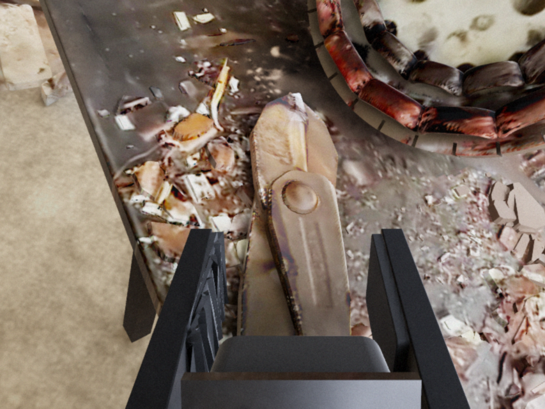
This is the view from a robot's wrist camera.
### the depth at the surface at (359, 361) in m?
Around 0.07 m.

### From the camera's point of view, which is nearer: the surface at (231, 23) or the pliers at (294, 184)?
The pliers at (294, 184).

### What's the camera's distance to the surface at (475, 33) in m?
Around 0.20 m.

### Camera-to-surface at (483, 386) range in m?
Around 0.19 m.

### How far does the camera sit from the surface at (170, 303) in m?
Around 0.13 m.

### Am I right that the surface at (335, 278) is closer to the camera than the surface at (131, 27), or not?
Yes.

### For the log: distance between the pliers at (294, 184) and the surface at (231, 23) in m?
Around 0.11 m.

